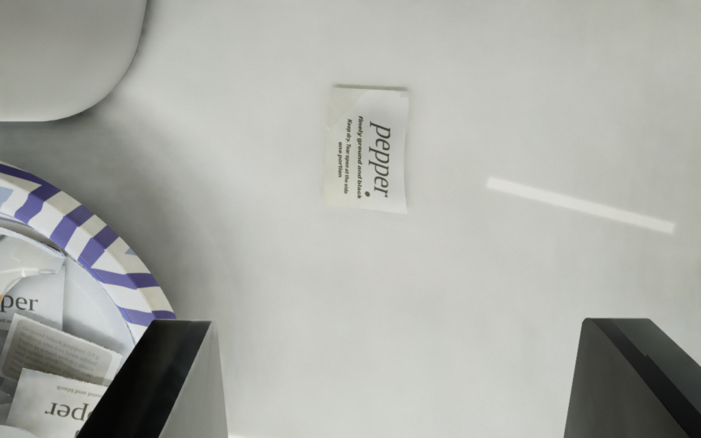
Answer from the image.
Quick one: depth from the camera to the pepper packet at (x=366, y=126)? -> Estimated at 0.172 meters.
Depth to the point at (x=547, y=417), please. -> It's 0.193 meters away.
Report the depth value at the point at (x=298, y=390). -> The depth is 0.190 meters.
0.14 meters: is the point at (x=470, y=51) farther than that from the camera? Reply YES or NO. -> YES
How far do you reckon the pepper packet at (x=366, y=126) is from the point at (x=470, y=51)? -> Somewhere around 0.040 meters.
